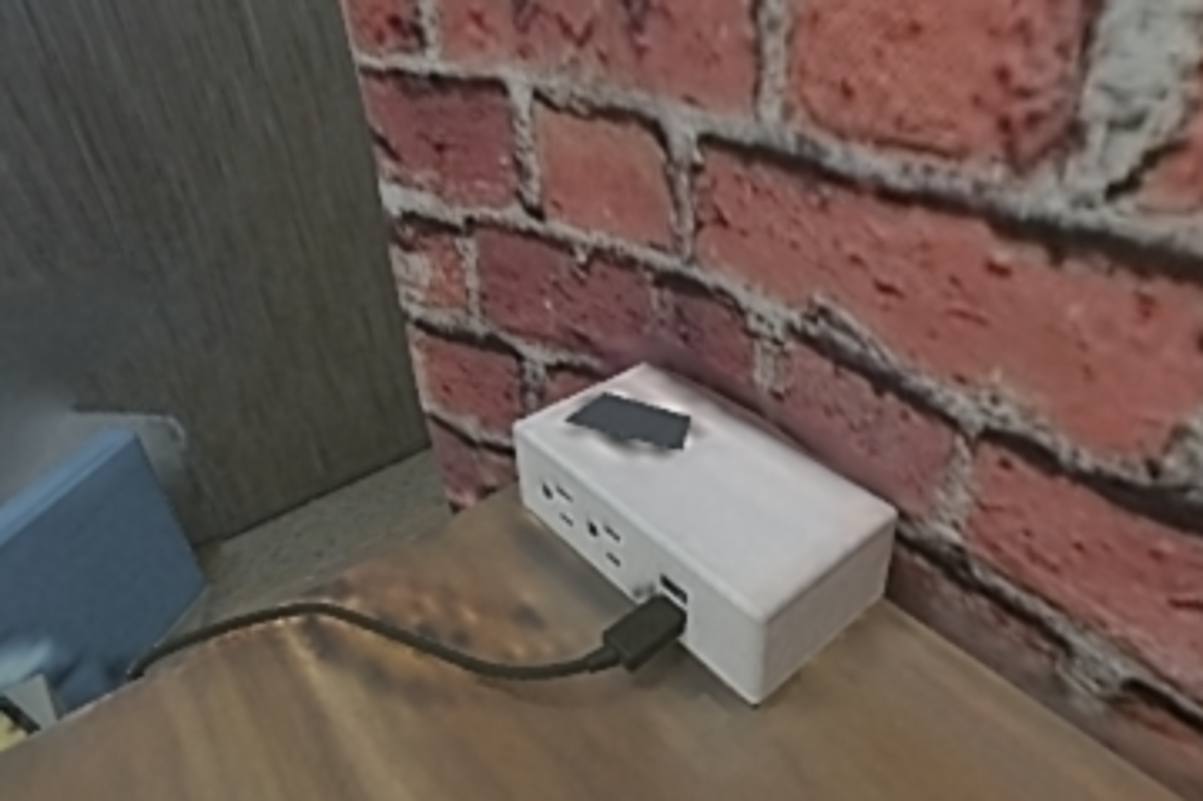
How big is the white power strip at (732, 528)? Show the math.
Physical size ~ 14.1 cm
Edge pixels: (579, 393), (844, 627)
Size in the image = sqrt((844 - 579)**2 + (627 - 393)**2) = 354 px
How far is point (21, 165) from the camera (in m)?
1.145
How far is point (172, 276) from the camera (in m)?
1.333
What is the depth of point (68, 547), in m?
1.164
